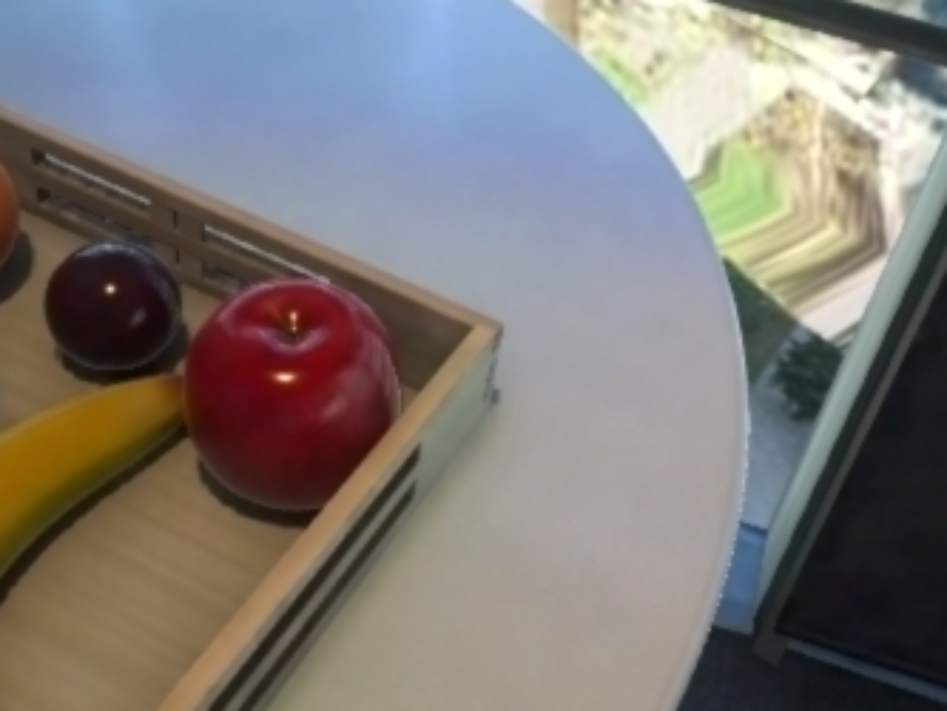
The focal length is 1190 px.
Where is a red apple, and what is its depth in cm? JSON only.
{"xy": [260, 419], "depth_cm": 39.0}
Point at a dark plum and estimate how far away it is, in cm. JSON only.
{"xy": [118, 328], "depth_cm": 44.5}
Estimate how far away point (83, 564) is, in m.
0.407
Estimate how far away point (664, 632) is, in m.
0.430
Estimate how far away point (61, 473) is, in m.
0.400
